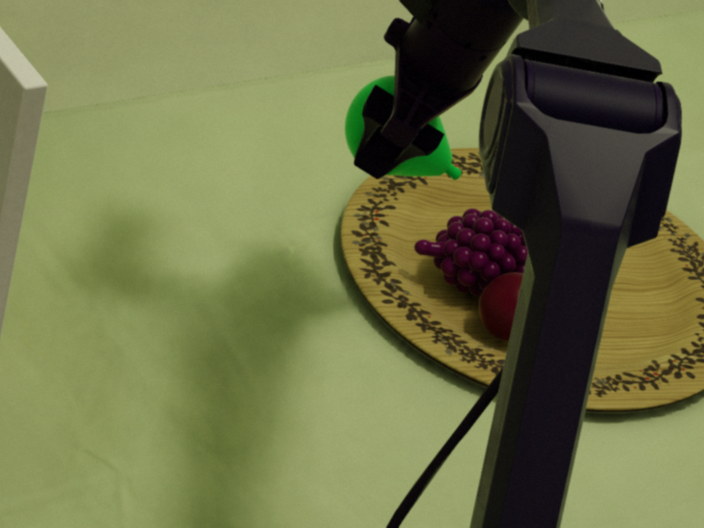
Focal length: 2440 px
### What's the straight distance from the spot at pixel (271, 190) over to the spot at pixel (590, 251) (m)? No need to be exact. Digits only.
0.7

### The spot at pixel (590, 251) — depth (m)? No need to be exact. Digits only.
1.2

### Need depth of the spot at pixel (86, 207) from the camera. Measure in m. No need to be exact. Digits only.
1.8

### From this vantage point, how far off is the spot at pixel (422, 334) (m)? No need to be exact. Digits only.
1.7

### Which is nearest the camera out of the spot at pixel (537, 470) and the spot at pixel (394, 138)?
spot at pixel (537, 470)

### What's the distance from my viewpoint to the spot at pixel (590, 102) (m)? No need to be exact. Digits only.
1.3

